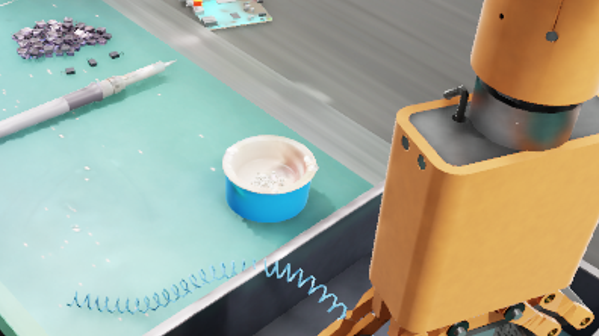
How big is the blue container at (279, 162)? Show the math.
True size ≈ 7.9 cm
Opposite edges: (225, 178), (311, 178)
Size in pixels = 311 - 225 = 86 px
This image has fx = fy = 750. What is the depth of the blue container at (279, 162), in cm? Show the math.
Distance from the camera = focal length × true size / size in pixels = 750 × 7.9 / 86 = 68.9 cm
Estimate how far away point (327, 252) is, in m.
0.632
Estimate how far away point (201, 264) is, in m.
0.673
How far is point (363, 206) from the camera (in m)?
0.637
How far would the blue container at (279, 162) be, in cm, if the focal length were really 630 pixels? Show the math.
Distance from the camera = focal length × true size / size in pixels = 630 × 7.9 / 86 = 57.9 cm
